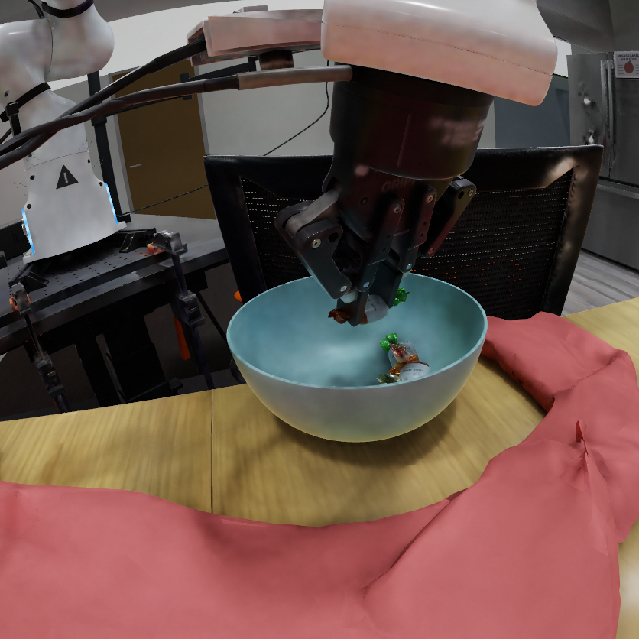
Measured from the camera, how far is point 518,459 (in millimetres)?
165

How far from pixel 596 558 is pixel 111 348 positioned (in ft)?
1.923

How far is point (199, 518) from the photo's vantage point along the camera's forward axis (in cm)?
16.9

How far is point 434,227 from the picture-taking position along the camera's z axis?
0.252 metres

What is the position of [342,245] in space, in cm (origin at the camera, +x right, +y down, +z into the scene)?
(1.4, -4.4, 23.3)

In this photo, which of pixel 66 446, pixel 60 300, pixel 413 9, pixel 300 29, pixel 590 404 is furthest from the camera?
pixel 60 300

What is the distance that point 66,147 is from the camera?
17.70 inches

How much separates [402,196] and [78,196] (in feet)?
1.658

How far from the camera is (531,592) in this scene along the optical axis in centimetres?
10.8

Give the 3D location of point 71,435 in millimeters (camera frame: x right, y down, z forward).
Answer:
(-197, 91, 259)

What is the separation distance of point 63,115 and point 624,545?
337 mm

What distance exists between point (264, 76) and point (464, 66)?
0.249 feet

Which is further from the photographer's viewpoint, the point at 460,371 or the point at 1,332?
the point at 1,332

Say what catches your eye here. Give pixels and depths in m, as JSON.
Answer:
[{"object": "mint", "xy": [400, 352], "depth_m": 0.292}]

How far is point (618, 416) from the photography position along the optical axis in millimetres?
186

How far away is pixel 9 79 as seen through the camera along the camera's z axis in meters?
0.353

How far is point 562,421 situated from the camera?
197mm

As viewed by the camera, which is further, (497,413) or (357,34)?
(497,413)
